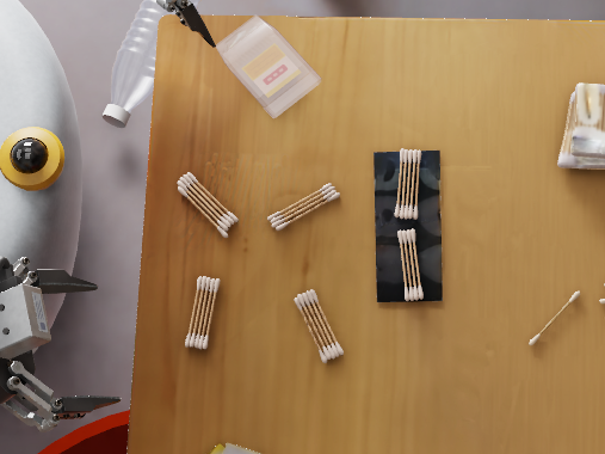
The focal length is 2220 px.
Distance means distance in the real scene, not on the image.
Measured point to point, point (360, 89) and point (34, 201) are 0.44 m apart.
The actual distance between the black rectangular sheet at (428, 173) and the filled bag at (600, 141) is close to 0.16 m.
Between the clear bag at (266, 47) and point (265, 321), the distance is 0.27 m.
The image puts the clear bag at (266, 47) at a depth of 2.13 m.
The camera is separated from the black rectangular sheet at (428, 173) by 2.09 m.
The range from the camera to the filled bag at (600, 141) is 2.06 m.
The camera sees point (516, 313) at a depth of 2.04 m.
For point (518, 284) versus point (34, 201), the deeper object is point (34, 201).
